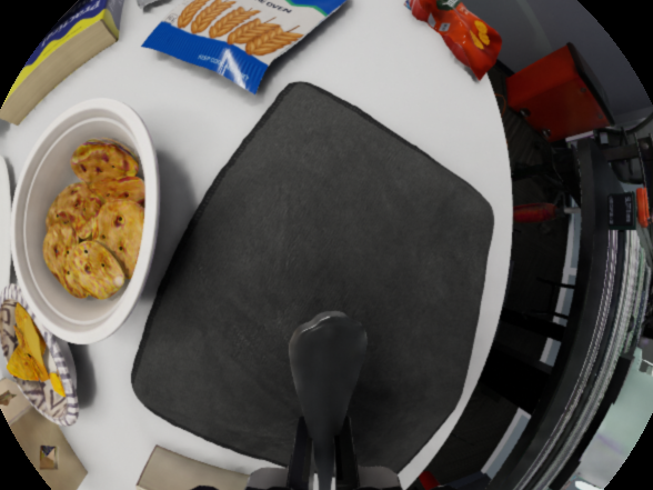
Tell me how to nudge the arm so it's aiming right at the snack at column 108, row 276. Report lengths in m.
0.142 m left, 0.059 m up

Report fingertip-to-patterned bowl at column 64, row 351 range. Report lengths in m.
0.239 m

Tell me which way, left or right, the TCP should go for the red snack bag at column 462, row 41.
Right

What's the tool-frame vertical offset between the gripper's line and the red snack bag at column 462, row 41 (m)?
0.297 m up

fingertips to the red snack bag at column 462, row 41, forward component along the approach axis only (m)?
0.096 m

